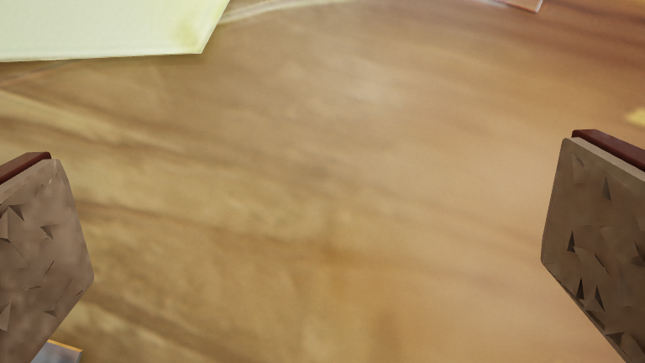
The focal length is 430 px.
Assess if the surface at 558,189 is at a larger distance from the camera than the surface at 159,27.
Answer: No.
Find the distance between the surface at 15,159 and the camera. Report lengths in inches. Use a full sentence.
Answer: The surface at 15,159 has a depth from the camera of 2.5 inches.
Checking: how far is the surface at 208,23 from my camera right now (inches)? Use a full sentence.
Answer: The camera sees the surface at 208,23 at a depth of 5.7 inches.
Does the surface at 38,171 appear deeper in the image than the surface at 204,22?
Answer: No.
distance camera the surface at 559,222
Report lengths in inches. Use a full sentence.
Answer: In camera coordinates, the surface at 559,222 has a depth of 2.6 inches.
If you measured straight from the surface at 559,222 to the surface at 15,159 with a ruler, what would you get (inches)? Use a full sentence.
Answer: A string stretched from the surface at 559,222 to the surface at 15,159 would measure 3.2 inches.
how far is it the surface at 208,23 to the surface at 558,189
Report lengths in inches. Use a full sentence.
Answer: A string stretched from the surface at 208,23 to the surface at 558,189 would measure 4.8 inches.
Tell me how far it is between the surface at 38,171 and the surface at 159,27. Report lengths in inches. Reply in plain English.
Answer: Straight-line distance, the surface at 38,171 to the surface at 159,27: 3.9 inches.
